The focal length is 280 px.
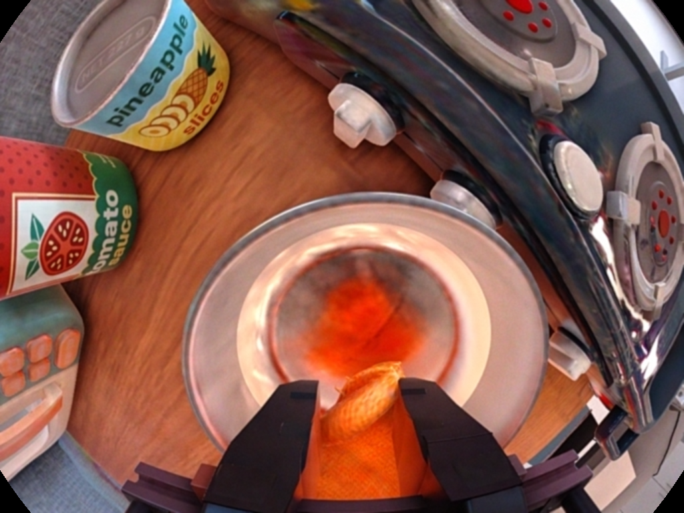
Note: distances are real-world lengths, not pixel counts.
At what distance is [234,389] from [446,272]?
3.87 inches

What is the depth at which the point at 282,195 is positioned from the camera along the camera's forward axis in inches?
4.44

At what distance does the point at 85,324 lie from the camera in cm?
12.6

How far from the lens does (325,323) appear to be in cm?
11.8

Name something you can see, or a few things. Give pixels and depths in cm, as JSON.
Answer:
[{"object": "tomato sauce can", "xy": [102, 234], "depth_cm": 9.1}]

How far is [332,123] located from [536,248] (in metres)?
0.092

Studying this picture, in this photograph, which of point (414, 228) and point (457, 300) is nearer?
point (414, 228)

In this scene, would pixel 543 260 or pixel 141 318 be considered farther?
pixel 141 318

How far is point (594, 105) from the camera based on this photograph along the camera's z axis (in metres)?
0.064

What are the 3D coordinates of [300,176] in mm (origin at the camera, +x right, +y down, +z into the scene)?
(-17, -33, 111)

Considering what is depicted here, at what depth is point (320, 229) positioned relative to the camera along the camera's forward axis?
3.62 inches

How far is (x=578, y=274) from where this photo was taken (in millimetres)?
70

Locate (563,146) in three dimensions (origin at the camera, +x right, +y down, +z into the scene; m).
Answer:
(0.067, -0.033, 0.061)

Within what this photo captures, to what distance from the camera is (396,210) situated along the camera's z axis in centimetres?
6.7

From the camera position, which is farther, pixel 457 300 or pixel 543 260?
pixel 457 300

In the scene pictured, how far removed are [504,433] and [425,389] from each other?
0.049 m

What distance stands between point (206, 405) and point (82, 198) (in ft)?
0.311

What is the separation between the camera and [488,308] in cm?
9.6
